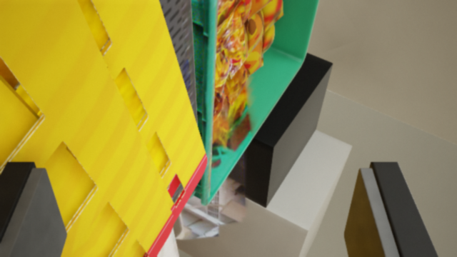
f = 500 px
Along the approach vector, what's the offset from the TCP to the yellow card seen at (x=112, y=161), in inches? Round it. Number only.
2
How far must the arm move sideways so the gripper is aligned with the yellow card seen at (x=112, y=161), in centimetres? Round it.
left: 4
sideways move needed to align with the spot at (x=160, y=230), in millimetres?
left: 32
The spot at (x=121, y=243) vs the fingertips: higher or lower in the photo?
lower
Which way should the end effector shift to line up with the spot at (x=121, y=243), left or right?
left
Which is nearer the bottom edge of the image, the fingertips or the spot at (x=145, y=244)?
the spot at (x=145, y=244)
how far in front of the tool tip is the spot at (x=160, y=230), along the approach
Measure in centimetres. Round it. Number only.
9
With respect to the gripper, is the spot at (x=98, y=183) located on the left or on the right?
left
